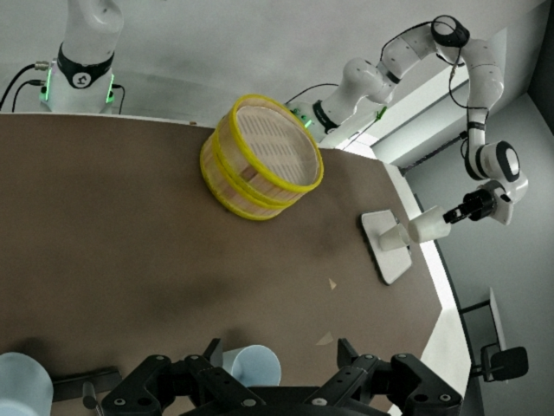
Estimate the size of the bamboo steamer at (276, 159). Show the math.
Actual span ≈ 19.5 cm
Edge pixels: (228, 111), (308, 191)
Span in pixels = sqrt((308 - 228)^2 + (191 - 111)^2) = 113 px
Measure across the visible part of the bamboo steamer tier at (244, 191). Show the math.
Actual span ≈ 19.3 cm
Edge pixels: (200, 150), (272, 217)
Span in pixels = sqrt((272 - 200)^2 + (217 - 150)^2) = 98 px
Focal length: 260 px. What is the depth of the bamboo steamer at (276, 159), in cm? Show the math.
Distance = focal length * actual span / span in pixels = 260 * 19.5 / 113 = 44.9 cm
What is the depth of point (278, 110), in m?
0.55
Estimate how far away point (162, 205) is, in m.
0.40
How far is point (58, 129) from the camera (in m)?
0.32
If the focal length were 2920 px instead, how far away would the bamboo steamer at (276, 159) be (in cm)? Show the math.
Distance = focal length * actual span / span in pixels = 2920 * 19.5 / 113 = 503.9 cm
